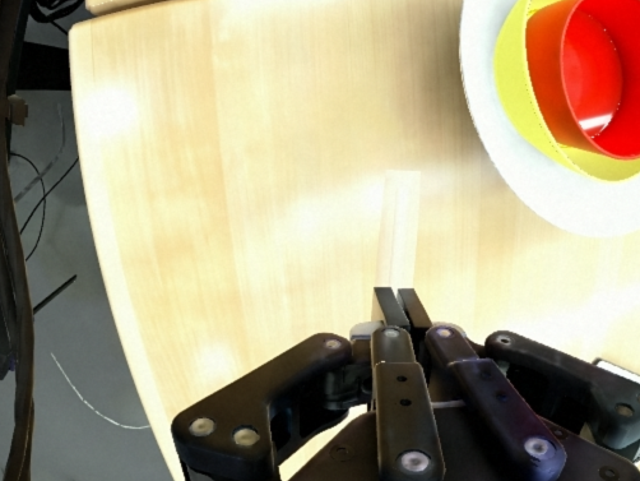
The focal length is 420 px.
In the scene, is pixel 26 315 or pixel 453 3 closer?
pixel 26 315

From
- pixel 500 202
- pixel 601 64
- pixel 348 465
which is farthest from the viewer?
pixel 500 202

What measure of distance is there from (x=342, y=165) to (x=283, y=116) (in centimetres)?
4.5

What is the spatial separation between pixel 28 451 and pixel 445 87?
0.850 ft

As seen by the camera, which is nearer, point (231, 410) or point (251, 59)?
point (231, 410)

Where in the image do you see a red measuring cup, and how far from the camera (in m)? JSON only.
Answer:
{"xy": [622, 86], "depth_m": 0.196}

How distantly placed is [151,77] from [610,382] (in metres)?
0.264

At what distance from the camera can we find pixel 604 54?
0.190 meters

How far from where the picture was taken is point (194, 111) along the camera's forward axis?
0.763 feet

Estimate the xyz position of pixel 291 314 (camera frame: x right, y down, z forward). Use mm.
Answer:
(-19, 49, 273)

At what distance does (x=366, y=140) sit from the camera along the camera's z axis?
241mm

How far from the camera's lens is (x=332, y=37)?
0.223 m

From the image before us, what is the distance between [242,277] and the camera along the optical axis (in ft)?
0.867

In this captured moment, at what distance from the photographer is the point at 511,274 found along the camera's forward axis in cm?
27.0

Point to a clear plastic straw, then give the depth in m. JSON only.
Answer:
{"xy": [404, 227], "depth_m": 0.158}

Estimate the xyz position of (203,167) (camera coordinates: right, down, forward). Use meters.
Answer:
(-0.070, -0.044, 0.243)

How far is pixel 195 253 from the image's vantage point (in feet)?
0.848

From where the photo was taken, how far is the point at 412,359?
0.109 m

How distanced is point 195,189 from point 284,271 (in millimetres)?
76
